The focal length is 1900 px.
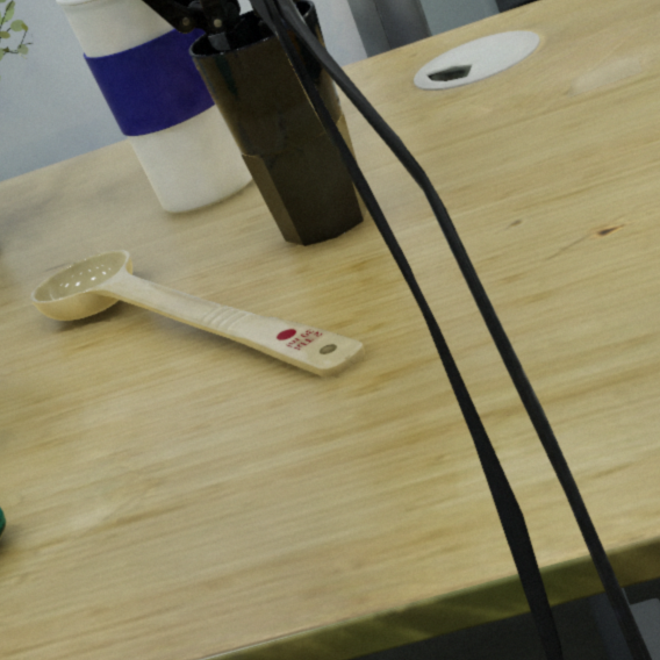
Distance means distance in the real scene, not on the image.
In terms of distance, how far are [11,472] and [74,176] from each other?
0.489 metres

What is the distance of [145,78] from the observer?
1.204 metres

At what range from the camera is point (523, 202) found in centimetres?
105.8

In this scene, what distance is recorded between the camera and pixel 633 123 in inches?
43.53

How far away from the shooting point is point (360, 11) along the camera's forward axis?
1.472 m

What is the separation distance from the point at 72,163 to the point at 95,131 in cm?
7.1

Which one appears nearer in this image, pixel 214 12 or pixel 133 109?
pixel 214 12

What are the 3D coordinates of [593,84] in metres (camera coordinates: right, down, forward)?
(0.165, -0.155, 1.193)

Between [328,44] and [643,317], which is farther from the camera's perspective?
[328,44]

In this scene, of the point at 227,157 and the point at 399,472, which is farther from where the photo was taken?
the point at 227,157

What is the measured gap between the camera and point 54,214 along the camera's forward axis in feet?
4.465

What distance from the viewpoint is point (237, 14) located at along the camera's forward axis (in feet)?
3.577

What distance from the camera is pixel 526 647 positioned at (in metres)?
2.138

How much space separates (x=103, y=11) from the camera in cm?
118.6

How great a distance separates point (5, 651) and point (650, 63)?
59.2 centimetres

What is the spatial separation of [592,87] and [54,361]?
37.7 cm

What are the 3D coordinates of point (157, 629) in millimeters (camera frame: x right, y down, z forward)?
(-71, 124, 784)
